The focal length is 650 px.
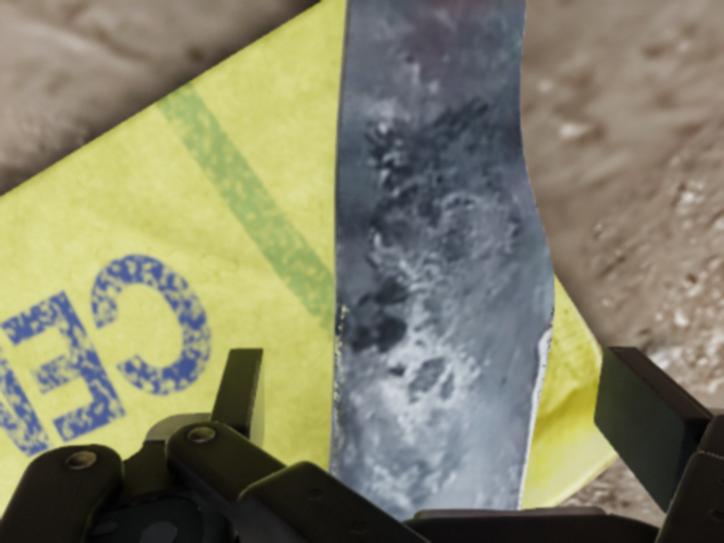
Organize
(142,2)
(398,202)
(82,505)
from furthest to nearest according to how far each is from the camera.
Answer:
(142,2)
(398,202)
(82,505)

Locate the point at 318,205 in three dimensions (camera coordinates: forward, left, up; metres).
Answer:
(0.215, 0.014, 0.022)

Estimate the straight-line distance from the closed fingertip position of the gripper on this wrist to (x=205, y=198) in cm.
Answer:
9.4

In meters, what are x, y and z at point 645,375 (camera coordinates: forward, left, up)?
(0.146, -0.064, -0.023)

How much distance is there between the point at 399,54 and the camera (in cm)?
14.5

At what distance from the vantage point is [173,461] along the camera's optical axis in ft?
0.35

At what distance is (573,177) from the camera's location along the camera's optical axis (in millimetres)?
218

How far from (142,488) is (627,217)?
0.588ft

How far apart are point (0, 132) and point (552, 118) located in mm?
190

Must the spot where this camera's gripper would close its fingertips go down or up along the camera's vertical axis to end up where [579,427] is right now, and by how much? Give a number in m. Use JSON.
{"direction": "down", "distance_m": 0.031}

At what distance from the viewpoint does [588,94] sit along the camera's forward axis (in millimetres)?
205

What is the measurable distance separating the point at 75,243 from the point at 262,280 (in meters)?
0.07

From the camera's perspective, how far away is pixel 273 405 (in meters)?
0.23

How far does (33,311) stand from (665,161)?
22.5 centimetres

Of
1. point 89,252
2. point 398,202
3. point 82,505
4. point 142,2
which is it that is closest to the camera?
point 82,505

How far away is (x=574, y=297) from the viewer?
0.774 feet

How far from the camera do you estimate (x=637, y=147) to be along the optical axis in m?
0.21

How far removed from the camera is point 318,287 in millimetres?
224

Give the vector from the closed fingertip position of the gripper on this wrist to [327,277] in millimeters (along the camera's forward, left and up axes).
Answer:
(48, 29, 22)

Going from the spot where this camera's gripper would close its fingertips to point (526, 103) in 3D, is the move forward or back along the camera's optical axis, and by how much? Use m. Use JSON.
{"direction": "forward", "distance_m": 0.033}

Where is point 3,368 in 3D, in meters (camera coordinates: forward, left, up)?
(0.245, 0.135, -0.036)

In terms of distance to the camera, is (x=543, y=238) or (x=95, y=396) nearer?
(x=543, y=238)

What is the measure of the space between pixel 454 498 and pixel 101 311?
137 mm

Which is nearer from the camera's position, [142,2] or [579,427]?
[142,2]

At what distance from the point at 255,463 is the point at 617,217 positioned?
165 mm

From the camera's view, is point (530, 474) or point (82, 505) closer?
point (82, 505)

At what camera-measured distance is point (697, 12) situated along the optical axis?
19.2 centimetres
